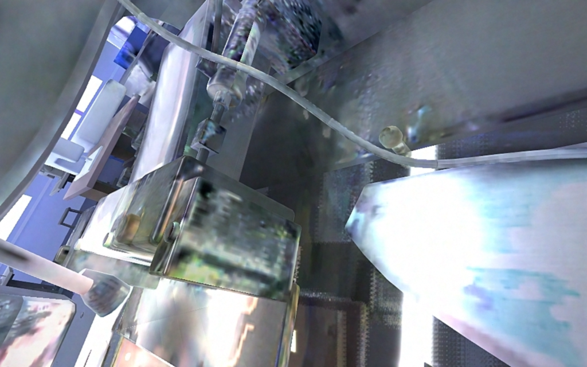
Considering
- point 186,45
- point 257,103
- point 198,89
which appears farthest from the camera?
point 257,103

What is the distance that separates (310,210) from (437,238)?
0.09 meters

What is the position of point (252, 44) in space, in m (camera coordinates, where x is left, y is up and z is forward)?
(0.029, 0.098, 0.195)

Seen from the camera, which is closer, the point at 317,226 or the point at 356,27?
the point at 317,226

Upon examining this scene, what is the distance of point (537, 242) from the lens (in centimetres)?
11.2

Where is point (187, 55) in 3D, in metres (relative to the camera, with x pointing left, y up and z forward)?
(0.080, 0.097, 0.211)

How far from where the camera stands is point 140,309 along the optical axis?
0.786ft

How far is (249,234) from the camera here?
0.403 feet

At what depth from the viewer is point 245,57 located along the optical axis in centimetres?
18.7

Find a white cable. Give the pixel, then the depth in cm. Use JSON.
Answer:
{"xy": [319, 113], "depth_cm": 14.0}

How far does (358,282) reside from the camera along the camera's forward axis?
0.16 m

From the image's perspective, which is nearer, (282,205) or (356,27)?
(282,205)

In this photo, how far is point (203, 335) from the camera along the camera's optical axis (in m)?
0.17

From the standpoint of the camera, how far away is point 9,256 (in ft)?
0.42

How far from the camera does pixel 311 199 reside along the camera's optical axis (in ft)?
0.69

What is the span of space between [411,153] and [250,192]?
10.0cm

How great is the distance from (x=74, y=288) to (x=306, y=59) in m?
0.23

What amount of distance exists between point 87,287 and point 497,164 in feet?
0.72
